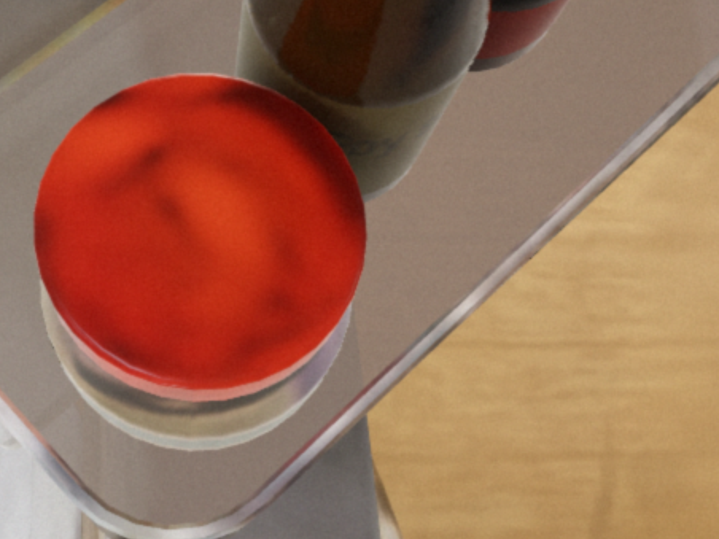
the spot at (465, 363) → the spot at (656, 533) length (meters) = 0.3
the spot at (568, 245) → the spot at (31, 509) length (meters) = 1.0
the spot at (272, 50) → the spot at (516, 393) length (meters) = 1.1
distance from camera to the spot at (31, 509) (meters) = 0.4
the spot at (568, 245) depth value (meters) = 1.3
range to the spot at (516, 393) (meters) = 1.3
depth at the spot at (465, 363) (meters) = 1.3
